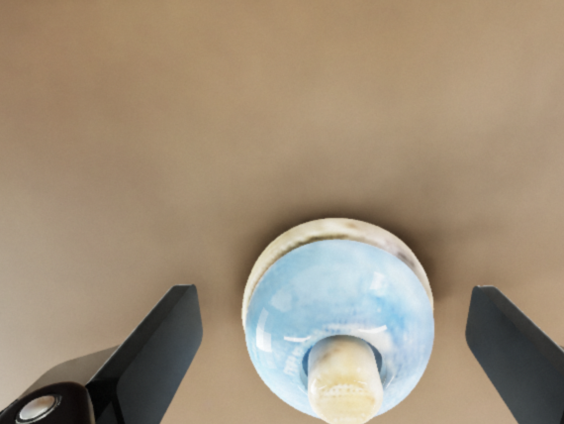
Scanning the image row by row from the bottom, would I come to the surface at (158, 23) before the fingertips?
No.
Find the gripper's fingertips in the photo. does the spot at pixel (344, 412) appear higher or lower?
Lower.
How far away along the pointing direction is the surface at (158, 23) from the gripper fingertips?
0.6cm.
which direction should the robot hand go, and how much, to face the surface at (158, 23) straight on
5.2cm left and 8.4cm up.
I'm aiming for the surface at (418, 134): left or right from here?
Right.
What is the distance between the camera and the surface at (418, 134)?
9.5cm.
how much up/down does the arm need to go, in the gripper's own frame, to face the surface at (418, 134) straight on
5.2cm up.
